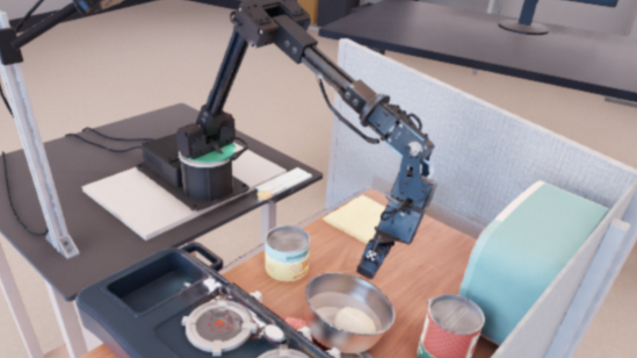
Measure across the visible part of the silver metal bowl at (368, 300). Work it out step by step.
Actual size ≈ 11.7 cm
Opposite edges: (305, 312), (394, 312)
Apparent size = 394 - 305 = 89 px
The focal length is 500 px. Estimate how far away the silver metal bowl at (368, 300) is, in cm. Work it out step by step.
Depth = focal length × actual size / apparent size = 500 × 11.7 / 89 = 65.7 cm
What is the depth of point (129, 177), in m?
0.95
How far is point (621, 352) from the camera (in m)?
1.64
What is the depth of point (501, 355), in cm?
40.1
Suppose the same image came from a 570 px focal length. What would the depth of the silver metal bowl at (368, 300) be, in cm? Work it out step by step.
Depth = focal length × actual size / apparent size = 570 × 11.7 / 89 = 74.9 cm
